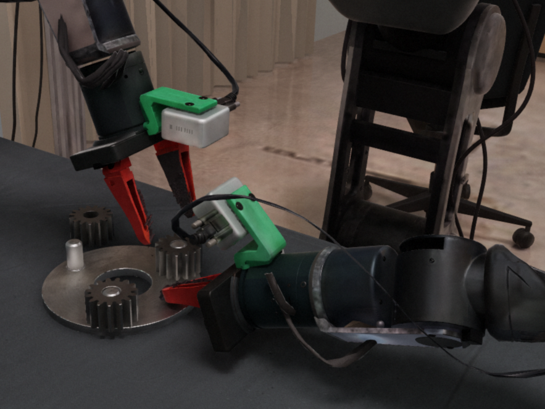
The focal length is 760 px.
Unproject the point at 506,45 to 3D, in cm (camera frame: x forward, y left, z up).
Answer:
(227.4, -70.6, 48.0)

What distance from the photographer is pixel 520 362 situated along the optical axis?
0.60 metres

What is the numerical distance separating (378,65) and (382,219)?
0.22 meters

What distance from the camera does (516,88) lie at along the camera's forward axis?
7.717 ft

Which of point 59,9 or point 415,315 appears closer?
point 415,315

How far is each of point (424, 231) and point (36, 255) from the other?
0.51 metres

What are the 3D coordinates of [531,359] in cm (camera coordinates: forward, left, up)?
(60.4, -20.7, -12.4)

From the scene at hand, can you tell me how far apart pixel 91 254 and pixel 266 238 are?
220 mm

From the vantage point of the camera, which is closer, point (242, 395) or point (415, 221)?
point (242, 395)

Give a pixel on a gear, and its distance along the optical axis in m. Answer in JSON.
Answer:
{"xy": [181, 260], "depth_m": 0.673}

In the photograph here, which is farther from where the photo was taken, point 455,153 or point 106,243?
point 455,153

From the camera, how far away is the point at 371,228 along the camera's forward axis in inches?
41.86

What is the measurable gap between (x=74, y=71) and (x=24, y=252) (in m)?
0.22

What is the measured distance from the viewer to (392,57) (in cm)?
97.5

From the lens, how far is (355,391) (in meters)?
0.56

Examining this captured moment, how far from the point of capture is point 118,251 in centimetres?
71.7

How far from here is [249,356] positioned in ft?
1.95

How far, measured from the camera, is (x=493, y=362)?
59.9cm
